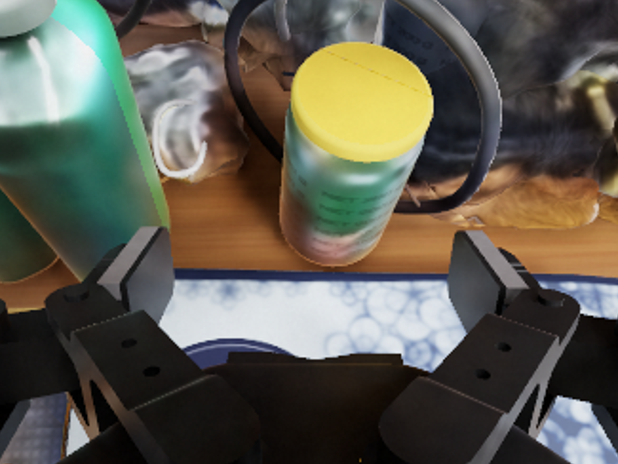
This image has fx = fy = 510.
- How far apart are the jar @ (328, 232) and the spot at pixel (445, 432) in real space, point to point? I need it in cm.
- 22.0 centimeters.
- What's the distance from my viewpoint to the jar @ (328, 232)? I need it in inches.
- 11.0 inches.
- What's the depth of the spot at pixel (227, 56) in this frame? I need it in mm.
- 301 millimeters.
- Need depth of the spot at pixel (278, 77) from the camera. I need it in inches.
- 15.3 inches.
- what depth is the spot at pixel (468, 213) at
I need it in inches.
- 13.5 inches.
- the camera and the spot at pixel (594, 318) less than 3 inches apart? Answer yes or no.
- No.
